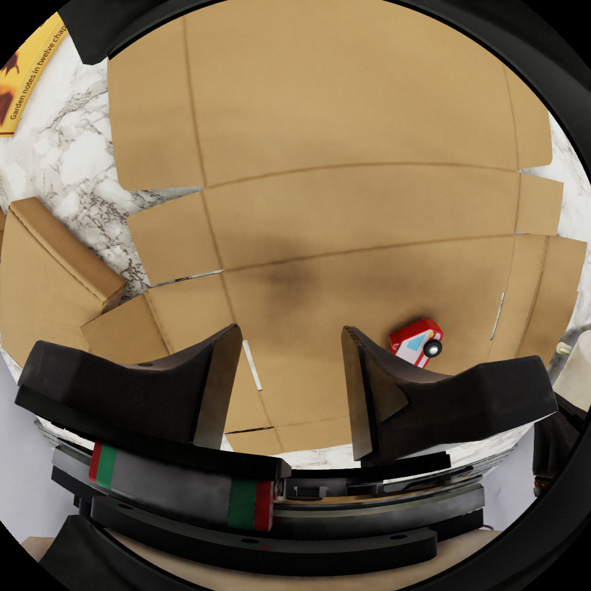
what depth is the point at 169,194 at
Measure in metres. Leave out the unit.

0.150

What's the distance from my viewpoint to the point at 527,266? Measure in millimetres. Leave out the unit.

188

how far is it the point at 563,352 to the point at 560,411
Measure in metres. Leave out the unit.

0.241

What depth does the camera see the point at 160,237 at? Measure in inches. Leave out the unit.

6.1

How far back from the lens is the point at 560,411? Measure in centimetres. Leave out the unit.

11.5

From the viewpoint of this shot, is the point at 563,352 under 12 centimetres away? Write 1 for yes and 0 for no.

0

